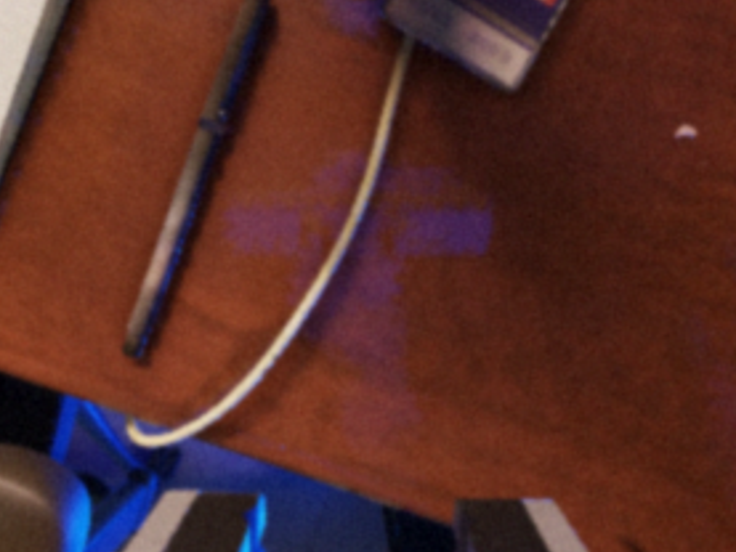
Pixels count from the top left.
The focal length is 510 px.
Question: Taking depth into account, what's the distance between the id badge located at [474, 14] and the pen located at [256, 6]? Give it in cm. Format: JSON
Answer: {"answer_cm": 7.8}

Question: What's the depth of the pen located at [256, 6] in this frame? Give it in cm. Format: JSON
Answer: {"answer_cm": 17.0}

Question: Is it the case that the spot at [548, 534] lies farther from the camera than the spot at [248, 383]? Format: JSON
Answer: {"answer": false}

